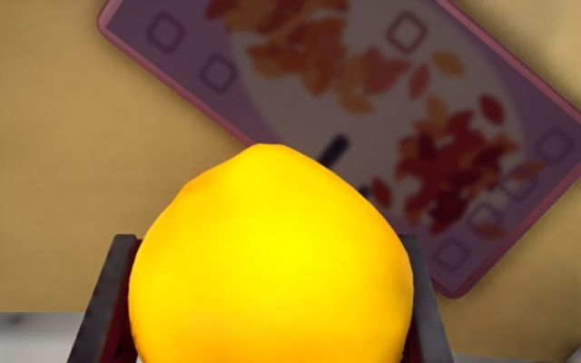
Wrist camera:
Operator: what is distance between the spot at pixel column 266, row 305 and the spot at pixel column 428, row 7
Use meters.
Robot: 0.119
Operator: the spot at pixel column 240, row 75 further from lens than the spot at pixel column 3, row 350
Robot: No
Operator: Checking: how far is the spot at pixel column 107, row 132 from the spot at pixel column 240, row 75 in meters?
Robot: 0.055
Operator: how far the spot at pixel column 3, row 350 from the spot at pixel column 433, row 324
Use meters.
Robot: 0.178
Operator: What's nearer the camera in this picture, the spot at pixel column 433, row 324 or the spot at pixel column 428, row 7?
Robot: spot at pixel column 433, row 324
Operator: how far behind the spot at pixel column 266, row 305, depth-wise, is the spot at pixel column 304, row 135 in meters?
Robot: 0.087
